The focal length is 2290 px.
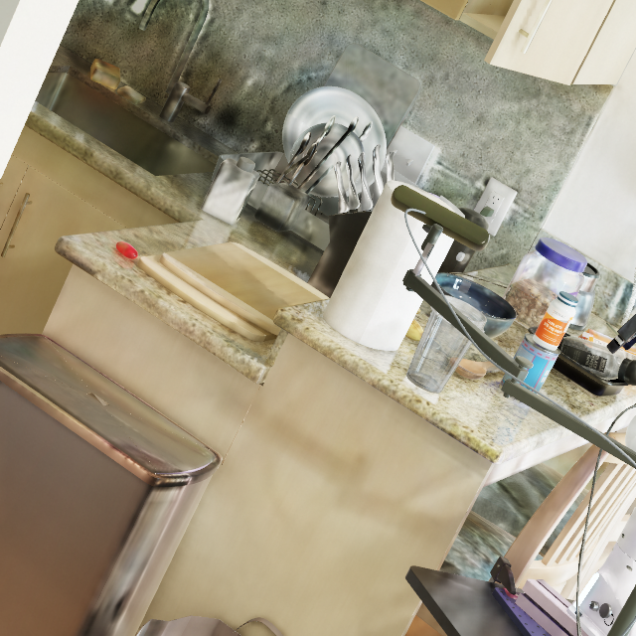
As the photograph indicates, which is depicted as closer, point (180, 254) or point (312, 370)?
point (312, 370)

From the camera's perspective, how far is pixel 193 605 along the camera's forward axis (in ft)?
14.255

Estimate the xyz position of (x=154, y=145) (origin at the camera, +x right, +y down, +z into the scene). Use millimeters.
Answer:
(-391, -412, 5470)

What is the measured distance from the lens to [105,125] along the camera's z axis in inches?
217.40

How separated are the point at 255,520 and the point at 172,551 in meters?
0.165

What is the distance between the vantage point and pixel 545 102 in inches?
203.10

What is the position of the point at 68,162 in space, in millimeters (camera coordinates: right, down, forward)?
(-551, -343, 5046)

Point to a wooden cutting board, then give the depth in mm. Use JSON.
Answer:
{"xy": [273, 286], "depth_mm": 4555}

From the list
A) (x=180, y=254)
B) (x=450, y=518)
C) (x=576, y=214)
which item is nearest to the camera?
(x=450, y=518)

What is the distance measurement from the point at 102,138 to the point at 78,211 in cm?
52.1

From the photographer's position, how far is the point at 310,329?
4.151m

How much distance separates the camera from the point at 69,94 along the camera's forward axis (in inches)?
218.82

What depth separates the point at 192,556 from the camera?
4335 mm

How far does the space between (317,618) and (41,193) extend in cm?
134.0

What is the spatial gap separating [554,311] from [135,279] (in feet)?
2.587

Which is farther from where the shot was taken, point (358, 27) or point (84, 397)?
point (358, 27)

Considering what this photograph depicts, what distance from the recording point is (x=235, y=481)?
4278 millimetres

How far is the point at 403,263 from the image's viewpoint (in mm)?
4140
